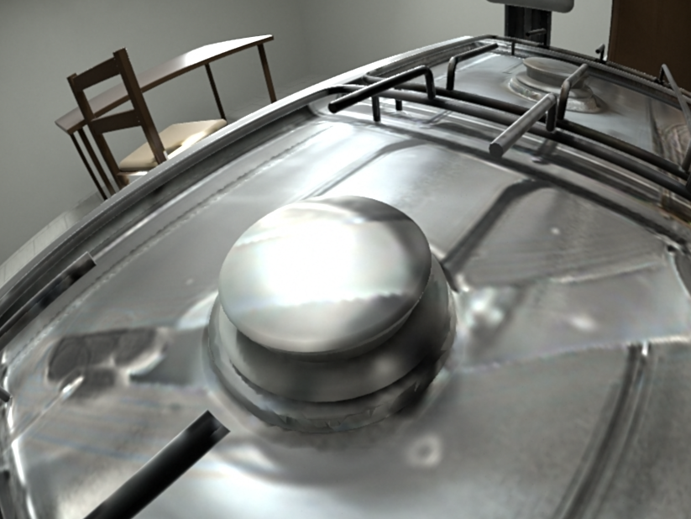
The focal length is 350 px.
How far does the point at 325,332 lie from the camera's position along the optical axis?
0.066 metres

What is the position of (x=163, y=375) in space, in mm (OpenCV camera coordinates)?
(-53, 33, 89)

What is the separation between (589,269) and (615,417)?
50 millimetres

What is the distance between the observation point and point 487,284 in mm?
99

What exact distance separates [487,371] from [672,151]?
211 mm

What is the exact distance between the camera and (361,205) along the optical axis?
0.309ft

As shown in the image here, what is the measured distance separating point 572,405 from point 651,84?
14.27 inches

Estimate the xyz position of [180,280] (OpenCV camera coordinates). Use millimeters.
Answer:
(-59, 7, 118)

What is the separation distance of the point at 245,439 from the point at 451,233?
89 mm

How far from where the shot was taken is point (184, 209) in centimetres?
15.3

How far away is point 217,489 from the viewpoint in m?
0.065

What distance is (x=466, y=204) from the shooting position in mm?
127

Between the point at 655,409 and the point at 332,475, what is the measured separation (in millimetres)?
83

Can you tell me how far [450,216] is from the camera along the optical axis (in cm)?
12.3

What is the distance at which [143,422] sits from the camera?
0.256 ft

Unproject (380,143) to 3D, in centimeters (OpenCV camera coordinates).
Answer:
(1.8, -5.9, 17.2)

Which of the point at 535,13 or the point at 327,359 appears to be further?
the point at 535,13

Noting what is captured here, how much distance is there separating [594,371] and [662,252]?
68mm

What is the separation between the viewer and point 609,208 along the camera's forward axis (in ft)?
0.383

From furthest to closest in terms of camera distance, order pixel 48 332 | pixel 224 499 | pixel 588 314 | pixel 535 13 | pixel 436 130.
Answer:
pixel 535 13
pixel 436 130
pixel 48 332
pixel 588 314
pixel 224 499

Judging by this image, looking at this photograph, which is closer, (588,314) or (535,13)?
(588,314)

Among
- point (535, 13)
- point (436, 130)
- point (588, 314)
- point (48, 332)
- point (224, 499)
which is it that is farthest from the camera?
point (535, 13)
